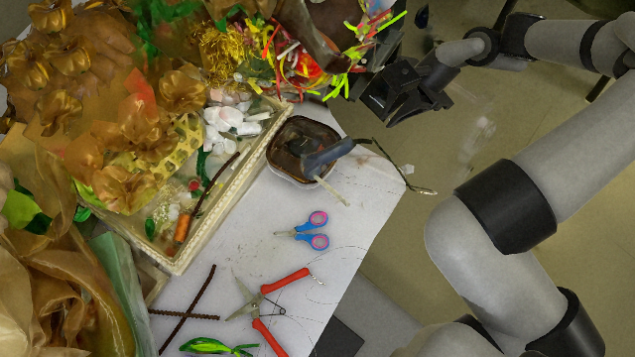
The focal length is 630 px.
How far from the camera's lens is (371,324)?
169.3 cm

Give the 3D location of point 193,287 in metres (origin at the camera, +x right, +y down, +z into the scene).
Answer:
(-0.237, 0.208, 1.210)

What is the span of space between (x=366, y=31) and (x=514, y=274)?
722mm

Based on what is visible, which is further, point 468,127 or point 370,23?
point 468,127

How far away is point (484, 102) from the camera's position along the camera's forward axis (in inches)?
81.36

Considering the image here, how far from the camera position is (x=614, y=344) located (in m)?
1.89

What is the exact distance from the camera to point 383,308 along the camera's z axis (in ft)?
5.59

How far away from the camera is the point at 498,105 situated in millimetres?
2066

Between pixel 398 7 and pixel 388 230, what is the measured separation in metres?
0.69

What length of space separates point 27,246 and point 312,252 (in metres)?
0.51

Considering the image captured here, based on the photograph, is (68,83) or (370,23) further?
(370,23)

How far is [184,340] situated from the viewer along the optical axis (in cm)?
118.5

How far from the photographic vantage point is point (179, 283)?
1211 millimetres

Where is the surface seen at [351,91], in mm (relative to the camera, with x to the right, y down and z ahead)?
(84, -213, 1550)

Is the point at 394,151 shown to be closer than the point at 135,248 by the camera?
No

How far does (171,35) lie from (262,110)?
0.801ft

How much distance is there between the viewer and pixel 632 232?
6.490 feet
